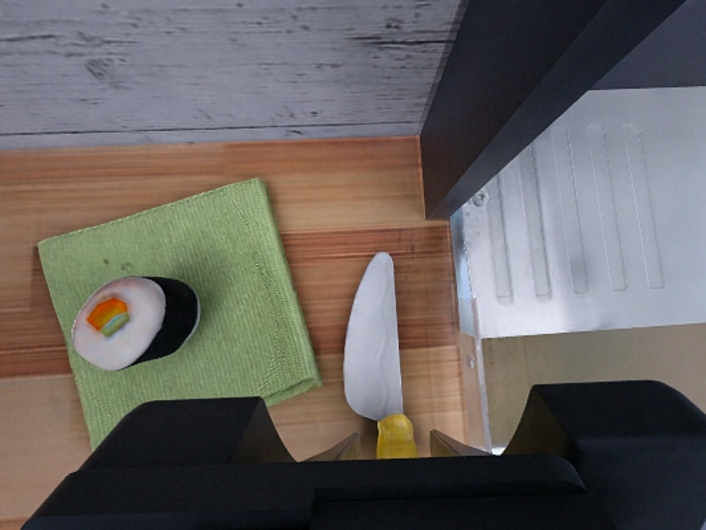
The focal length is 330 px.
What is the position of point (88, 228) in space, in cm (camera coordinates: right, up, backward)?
(-12.2, 1.7, -16.3)

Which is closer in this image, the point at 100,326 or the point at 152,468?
the point at 152,468

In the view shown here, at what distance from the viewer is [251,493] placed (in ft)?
0.116

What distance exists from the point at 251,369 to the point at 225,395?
0.051 ft

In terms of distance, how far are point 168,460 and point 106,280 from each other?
15.0 centimetres

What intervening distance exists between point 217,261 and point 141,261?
0.035 metres

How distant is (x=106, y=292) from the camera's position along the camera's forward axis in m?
0.123

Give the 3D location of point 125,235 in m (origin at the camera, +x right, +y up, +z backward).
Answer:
(-0.105, 0.014, -0.163)

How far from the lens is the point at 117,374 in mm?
156

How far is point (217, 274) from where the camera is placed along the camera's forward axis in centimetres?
16.0

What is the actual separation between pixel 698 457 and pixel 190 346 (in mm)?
166

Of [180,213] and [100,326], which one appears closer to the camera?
[100,326]

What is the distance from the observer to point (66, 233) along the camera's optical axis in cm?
16.3

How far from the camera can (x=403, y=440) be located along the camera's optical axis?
0.463 ft

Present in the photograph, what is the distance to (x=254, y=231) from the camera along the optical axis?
0.161 m

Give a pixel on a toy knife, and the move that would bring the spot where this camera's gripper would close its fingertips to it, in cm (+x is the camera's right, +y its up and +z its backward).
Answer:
[374, 351], offset (-0.9, 3.7, -0.6)

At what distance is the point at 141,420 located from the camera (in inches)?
1.88

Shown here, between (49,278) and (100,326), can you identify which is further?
(49,278)
